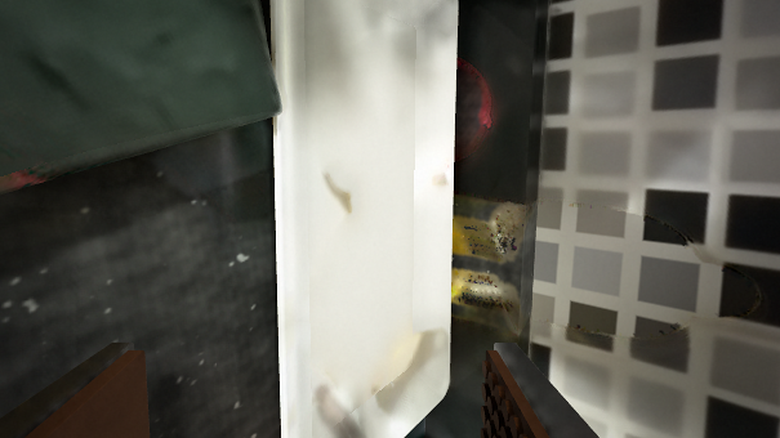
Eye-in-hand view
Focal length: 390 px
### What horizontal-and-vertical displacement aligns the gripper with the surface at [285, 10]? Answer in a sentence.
To center the surface at [285, 10] on the tool axis, the gripper moves 0.020 m left and 0.100 m up.

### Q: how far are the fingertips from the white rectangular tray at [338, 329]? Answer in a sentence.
The separation between the fingertips and the white rectangular tray at [338, 329] measures 0.099 m.

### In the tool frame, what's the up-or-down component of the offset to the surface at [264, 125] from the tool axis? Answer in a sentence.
To line the gripper up with the surface at [264, 125] in its own frame, it must move 0.059 m up.

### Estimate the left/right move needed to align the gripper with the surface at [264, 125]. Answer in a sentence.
The TCP must translate sideways to align with the surface at [264, 125], by 0.030 m left.

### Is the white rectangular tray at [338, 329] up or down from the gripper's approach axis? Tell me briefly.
Move down.

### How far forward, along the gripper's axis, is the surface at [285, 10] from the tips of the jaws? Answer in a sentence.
The gripper's remaining advance to be level with the surface at [285, 10] is 0.062 m.

